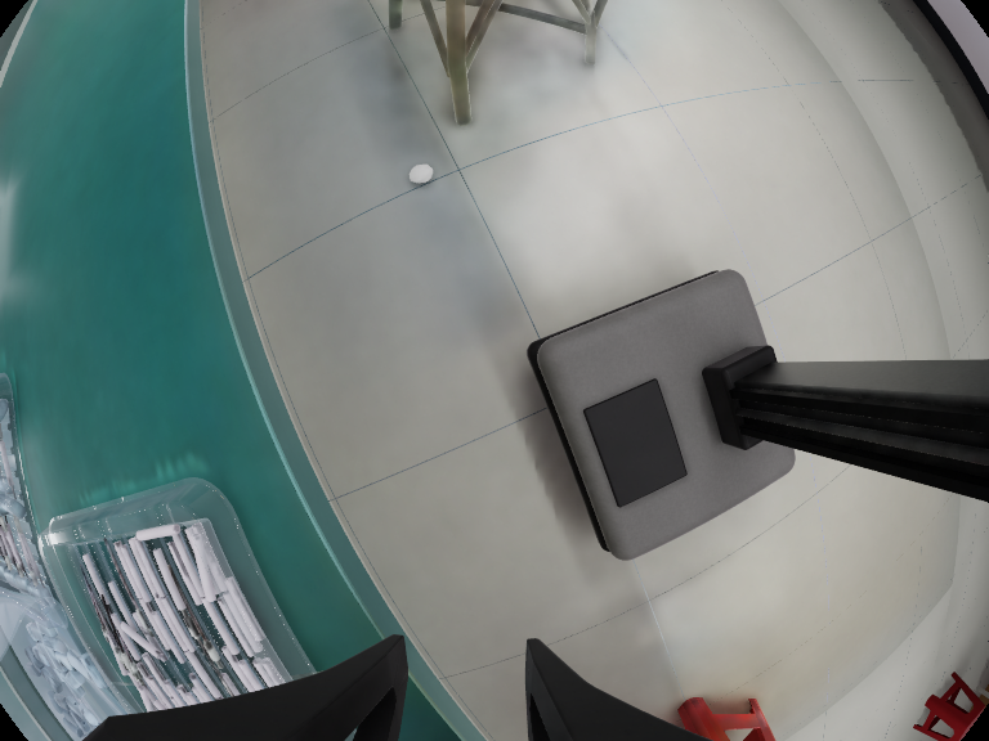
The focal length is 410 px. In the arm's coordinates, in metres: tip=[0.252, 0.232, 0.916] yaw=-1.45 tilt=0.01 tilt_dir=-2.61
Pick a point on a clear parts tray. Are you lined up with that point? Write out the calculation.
Clear parts tray: pixel (245, 579)
Going straight down, the gripper lands at: (490, 399)
Error right in the picture ≈ -0.110 m
Error up in the picture ≈ -0.028 m
Picture right, in the arm's axes = (cos(yaw), sin(yaw)) = (cos(-1.45), sin(-1.45)) = (0.121, -0.993)
Picture up, in the arm's axes = (-sin(yaw), cos(yaw)) = (0.993, 0.121)
Move = error right × picture right + error up × picture up = -0.110 × (0.121, -0.993) + (-0.028) × (0.993, 0.121) = (-0.041, 0.106) m
New position = tip + move = (0.252, 0.232) + (-0.041, 0.106) = (0.211, 0.338) m
Length of the move = √((-0.041)² + 0.106²) = 0.114 m
Lined up (within 0.02 m)? 0.114 ≥ 0.02, so no
